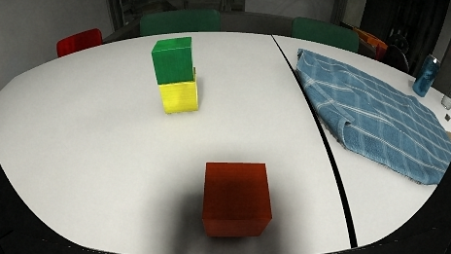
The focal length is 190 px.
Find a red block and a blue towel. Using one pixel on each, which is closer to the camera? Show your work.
Red block: pixel (247, 205), depth ≈ 13.4 cm
Blue towel: pixel (393, 139), depth ≈ 24.9 cm
Depths: 13.4 < 24.9
Closer to the camera: red block
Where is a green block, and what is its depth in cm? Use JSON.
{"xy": [166, 64], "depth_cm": 21.7}
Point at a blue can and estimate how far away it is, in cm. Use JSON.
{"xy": [422, 77], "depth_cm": 36.7}
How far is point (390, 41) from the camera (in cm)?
70.7
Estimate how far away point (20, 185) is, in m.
0.184
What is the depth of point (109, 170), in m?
0.211
